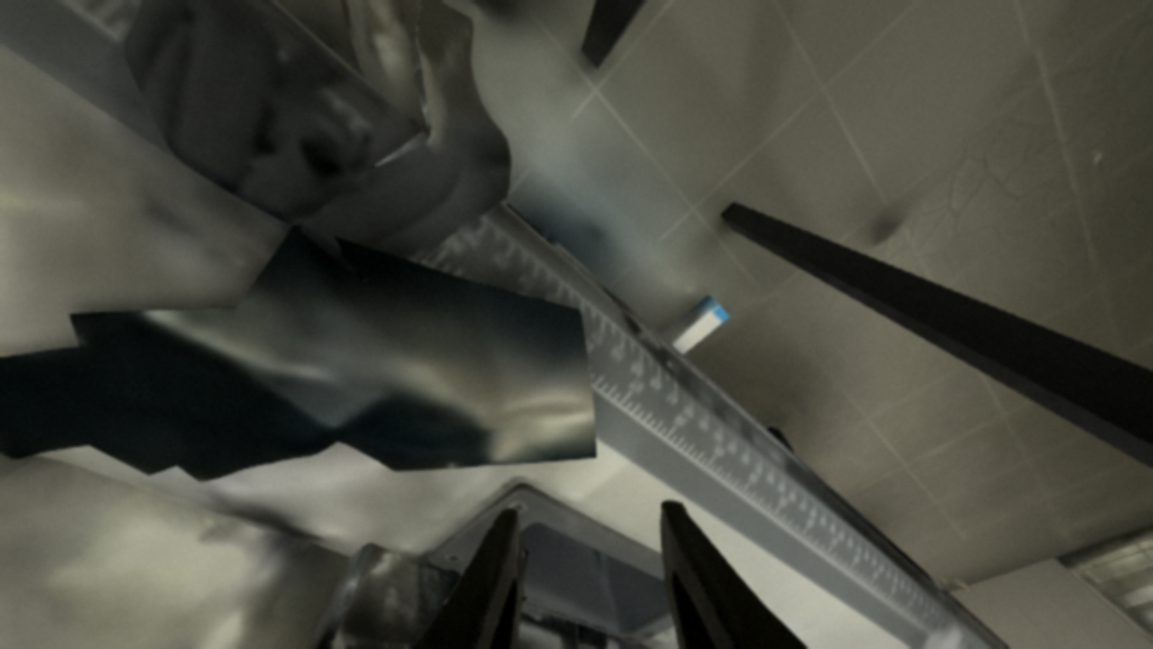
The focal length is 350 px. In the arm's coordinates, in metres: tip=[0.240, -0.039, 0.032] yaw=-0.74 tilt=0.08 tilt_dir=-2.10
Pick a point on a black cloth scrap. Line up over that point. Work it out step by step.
Black cloth scrap: at (490, 401)
Where the gripper would land: (582, 430)
Error right in the picture ≈ -0.027 m
Error up in the picture ≈ 0.020 m
Picture right, in the arm's axes = (cos(yaw), sin(yaw)) = (cos(-0.74), sin(-0.74)) = (0.738, -0.674)
Picture up, in the arm's axes = (-sin(yaw), cos(yaw)) = (0.674, 0.738)
Move = error right × picture right + error up × picture up = -0.027 × (0.738, -0.674) + 0.020 × (0.674, 0.738) = (-0.006, 0.033) m
Goal = tip + move = (0.240, -0.039) + (-0.006, 0.033) = (0.234, -0.006) m
Distance to move = √((-0.006)² + 0.033²) = 0.034 m
Lined up already (within 0.02 m)? 0.034 ≥ 0.02, so no
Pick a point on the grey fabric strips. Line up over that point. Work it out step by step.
Grey fabric strips: at (436, 47)
Where the gripper would land: (582, 430)
Error right in the picture ≈ -0.055 m
Error up in the picture ≈ 0.123 m
Picture right, in the arm's axes = (cos(yaw), sin(yaw)) = (cos(-0.74), sin(-0.74)) = (0.738, -0.674)
Picture up, in the arm's axes = (-sin(yaw), cos(yaw)) = (0.674, 0.738)
Move = error right × picture right + error up × picture up = -0.055 × (0.738, -0.674) + 0.123 × (0.674, 0.738) = (0.042, 0.128) m
Goal = tip + move = (0.240, -0.039) + (0.042, 0.128) = (0.282, 0.089) m
Distance to move = √(0.042² + 0.128²) = 0.135 m
Lined up already (within 0.02 m)? 0.135 ≥ 0.02, so no
